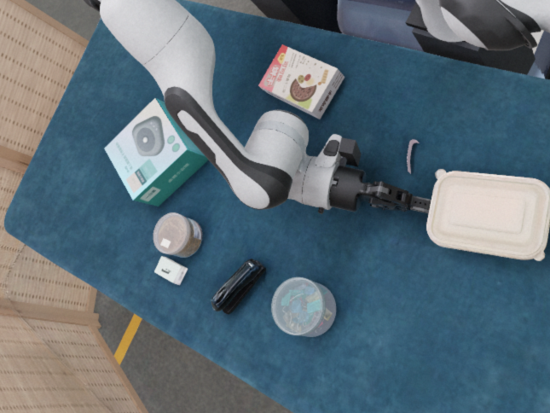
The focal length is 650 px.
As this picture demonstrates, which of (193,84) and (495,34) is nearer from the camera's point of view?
(495,34)

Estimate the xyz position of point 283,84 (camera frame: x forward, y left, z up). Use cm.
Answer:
(131.5, -1.7, 24.8)

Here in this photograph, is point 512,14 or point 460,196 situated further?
point 460,196

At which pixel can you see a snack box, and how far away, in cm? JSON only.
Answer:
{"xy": [293, 79], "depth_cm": 130.6}

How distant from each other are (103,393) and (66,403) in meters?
0.180

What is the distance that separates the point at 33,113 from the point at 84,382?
87.3cm

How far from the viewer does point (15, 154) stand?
205.4 cm

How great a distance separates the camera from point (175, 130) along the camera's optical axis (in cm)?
137.1

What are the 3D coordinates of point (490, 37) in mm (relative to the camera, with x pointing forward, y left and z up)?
(669, -224, 175)

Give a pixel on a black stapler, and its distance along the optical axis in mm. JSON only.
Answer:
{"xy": [230, 301], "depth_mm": 1275}

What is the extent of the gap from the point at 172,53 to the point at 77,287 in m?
1.537

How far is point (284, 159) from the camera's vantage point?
1045 mm

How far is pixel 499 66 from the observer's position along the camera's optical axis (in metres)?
1.303

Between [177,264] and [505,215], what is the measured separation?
0.672 meters

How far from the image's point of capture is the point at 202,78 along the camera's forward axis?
980mm

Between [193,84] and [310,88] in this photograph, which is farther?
[310,88]

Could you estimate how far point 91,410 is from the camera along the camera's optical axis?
6.417 feet

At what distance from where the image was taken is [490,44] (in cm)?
68.0

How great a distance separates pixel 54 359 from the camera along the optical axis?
6.615 ft
